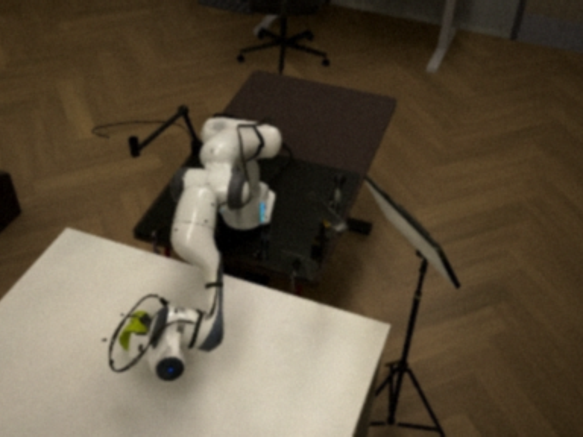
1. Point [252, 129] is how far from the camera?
6.8 feet
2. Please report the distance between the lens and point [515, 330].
10.2 feet
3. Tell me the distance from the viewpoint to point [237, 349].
6.8 feet
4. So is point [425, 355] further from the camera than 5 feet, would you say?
Yes
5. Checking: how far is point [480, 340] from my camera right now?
10.0 feet
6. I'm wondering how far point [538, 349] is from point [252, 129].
5.7 feet
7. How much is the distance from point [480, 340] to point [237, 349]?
4.6 feet
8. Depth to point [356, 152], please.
9.2 feet
